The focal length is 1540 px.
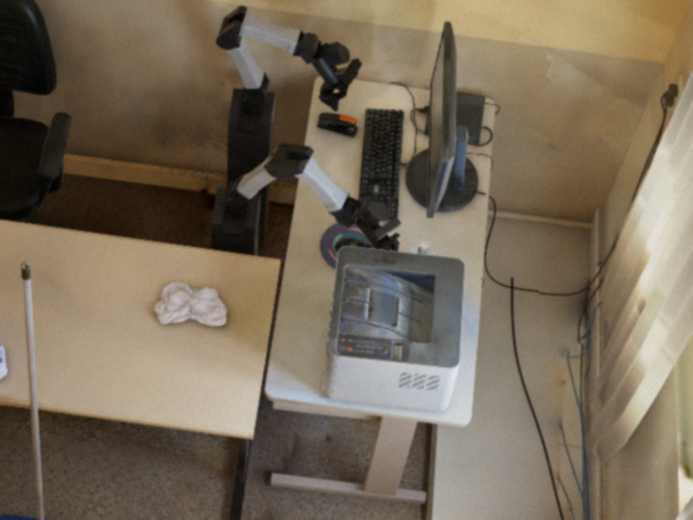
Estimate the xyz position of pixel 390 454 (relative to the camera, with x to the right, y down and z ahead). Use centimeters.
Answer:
(14.0, 62.0, 492.2)

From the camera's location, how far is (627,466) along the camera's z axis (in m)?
4.81

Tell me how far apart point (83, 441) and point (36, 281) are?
783 millimetres

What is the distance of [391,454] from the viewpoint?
4922 mm

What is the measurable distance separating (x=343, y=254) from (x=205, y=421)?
24.94 inches

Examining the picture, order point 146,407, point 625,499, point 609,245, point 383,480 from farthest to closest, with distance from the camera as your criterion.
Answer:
point 609,245 > point 383,480 > point 625,499 > point 146,407

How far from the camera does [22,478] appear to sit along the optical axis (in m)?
5.13

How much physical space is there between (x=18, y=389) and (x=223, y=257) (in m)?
0.75

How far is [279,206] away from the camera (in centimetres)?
582.6

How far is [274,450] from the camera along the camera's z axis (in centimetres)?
527.5

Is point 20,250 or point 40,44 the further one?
point 40,44

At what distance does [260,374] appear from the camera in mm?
4572

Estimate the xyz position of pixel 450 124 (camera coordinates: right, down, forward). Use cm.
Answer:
(31.0, -40.3, 457.5)

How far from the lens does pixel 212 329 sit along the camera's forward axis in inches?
182.59

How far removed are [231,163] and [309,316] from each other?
817mm

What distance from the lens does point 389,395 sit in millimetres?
4507

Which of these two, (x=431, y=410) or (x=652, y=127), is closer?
(x=431, y=410)

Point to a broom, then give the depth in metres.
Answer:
[25,285], 3.975 metres

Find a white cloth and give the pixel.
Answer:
(207, 311)

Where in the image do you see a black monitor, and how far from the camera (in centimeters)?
(430,164), 481.7 centimeters
